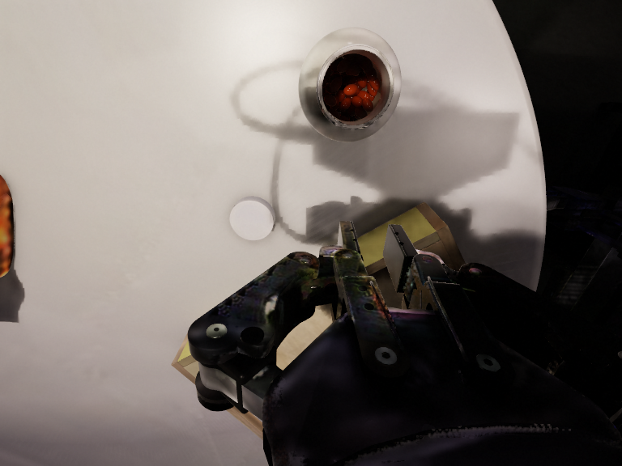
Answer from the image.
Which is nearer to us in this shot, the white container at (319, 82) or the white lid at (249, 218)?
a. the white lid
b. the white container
b

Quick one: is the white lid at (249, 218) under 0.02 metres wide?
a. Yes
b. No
b

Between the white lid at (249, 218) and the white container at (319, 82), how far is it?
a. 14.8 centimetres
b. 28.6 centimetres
a

